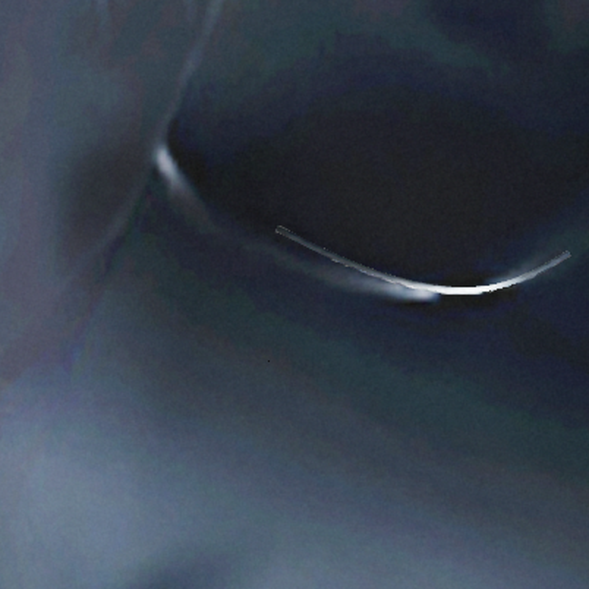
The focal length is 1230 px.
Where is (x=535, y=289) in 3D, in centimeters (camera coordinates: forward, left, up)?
(20.0, -3.9, 0.1)

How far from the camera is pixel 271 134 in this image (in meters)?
0.217

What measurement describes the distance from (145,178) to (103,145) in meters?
0.012

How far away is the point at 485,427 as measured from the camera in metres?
0.196

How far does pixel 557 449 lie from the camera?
0.628 ft

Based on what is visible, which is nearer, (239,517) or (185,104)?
(239,517)

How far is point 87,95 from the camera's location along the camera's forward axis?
0.235 meters

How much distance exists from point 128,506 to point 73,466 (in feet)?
0.041

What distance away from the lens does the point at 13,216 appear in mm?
232

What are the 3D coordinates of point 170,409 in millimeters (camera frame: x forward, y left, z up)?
(211, 21, -20)

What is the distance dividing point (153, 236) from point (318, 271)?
0.033 metres

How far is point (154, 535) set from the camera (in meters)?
0.209

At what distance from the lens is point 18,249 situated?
0.230 meters

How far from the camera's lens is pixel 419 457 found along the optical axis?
0.646 feet

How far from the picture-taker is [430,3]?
225 mm

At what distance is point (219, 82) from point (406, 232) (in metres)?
0.046

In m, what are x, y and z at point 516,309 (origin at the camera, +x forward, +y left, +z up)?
(0.199, -0.036, -0.002)

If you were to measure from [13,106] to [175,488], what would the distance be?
0.082m

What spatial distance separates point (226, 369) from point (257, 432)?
0.012 metres
